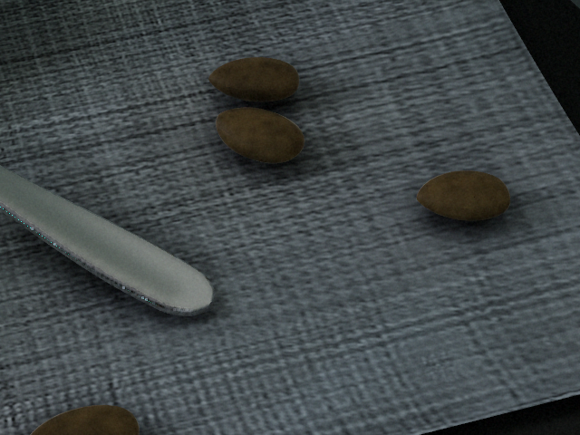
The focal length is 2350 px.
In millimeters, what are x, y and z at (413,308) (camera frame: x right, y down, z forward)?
(24, 18, 457)

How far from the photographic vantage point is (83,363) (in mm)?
448

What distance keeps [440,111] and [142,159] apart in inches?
2.57

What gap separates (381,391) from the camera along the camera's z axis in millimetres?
439

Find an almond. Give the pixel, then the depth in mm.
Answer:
(445, 199), 472 mm

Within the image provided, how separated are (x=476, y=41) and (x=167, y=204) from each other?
86 mm

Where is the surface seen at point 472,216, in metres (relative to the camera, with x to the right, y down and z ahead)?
(0.037, 0.000, 0.471)

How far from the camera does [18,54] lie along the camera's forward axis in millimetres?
527

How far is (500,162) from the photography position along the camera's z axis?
493 millimetres

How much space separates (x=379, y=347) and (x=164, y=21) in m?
0.12

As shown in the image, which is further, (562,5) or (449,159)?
(562,5)

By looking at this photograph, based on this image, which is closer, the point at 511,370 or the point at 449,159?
the point at 511,370

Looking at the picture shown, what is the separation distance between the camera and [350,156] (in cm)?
49.6

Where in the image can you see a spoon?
(80, 230)

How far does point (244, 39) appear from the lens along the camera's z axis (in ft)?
1.74

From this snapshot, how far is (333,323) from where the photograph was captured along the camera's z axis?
0.45 metres

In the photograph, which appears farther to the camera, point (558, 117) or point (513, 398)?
point (558, 117)

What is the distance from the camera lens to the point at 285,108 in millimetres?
509
